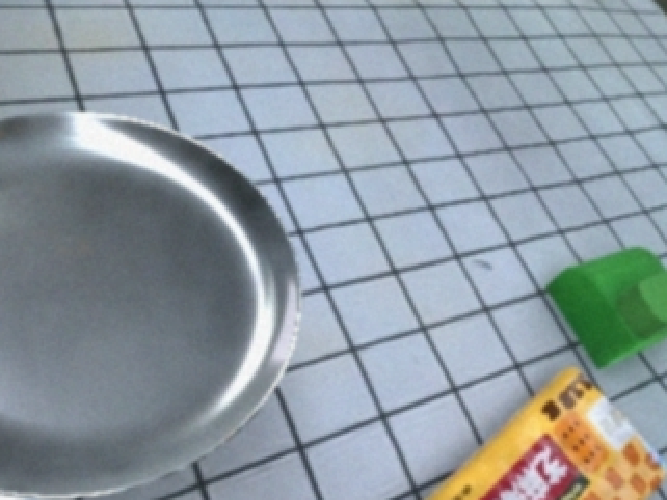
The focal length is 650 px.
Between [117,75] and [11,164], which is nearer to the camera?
[11,164]

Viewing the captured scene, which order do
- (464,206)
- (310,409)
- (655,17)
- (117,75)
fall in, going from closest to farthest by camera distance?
(310,409), (117,75), (464,206), (655,17)

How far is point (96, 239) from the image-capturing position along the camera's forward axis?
0.235 metres

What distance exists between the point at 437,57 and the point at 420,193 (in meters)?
0.150

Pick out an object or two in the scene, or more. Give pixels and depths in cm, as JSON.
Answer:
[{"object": "silver dish", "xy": [92, 260], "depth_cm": 23.0}, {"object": "green toy block", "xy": [657, 303], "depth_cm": 35.4}]

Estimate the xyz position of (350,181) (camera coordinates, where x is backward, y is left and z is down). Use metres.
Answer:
(-0.410, -0.011, -0.044)

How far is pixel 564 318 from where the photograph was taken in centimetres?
40.6

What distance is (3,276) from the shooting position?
0.713ft

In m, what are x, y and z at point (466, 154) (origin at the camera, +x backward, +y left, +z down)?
(-0.462, -0.097, -0.069)

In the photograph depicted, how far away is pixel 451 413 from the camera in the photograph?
13.47 inches

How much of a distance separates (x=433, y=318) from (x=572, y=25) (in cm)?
38.7

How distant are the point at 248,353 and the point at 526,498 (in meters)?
0.163

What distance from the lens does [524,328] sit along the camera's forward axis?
1.280 ft

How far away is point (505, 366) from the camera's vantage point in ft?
1.216

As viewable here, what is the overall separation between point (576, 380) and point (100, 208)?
258mm

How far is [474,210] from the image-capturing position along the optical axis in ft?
1.417

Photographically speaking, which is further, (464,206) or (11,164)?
(464,206)

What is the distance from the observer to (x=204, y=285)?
23.9 centimetres
